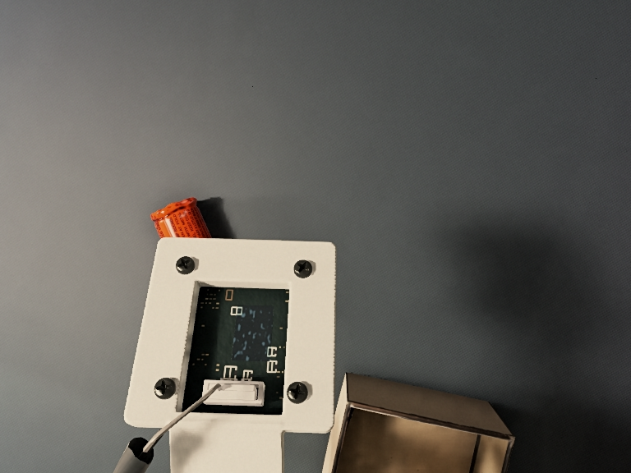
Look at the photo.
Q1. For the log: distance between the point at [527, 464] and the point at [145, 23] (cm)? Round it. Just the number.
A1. 26

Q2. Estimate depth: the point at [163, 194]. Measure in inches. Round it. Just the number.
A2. 9

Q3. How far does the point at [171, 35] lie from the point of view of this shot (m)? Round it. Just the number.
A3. 0.21

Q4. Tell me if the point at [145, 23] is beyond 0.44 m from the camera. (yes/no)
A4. No.

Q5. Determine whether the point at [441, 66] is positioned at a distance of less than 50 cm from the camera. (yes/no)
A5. Yes.

